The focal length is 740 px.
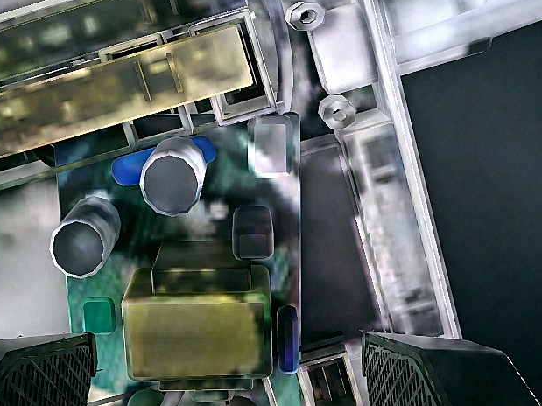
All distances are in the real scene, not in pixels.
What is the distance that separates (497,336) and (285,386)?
4.6cm

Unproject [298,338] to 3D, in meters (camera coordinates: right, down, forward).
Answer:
(0.004, 0.019, 0.106)

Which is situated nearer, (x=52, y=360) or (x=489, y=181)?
(x=52, y=360)

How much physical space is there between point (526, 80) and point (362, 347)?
0.060 m

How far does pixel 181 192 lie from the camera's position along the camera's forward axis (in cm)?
9.2

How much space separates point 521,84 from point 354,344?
0.172 feet

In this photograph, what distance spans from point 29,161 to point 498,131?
7.8cm

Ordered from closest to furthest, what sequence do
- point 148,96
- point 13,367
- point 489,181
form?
1. point 13,367
2. point 148,96
3. point 489,181

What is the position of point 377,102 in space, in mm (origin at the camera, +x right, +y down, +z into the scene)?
(16, -15, 114)

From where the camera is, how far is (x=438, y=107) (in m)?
0.126

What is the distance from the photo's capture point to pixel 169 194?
3.62 inches

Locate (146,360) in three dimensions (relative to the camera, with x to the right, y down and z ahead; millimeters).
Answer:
(-16, 21, 97)

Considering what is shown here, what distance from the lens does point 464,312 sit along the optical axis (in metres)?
0.136

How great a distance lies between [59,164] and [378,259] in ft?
0.158

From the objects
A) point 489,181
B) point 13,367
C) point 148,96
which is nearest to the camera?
point 13,367

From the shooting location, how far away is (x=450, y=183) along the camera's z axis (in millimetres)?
130

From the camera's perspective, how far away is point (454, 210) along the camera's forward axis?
0.131 metres

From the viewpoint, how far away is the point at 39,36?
11.0 cm

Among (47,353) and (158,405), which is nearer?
(47,353)

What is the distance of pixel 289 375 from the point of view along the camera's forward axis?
0.372ft

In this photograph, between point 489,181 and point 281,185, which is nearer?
point 281,185

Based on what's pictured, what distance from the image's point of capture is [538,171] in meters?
0.130

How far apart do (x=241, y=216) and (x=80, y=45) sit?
37mm
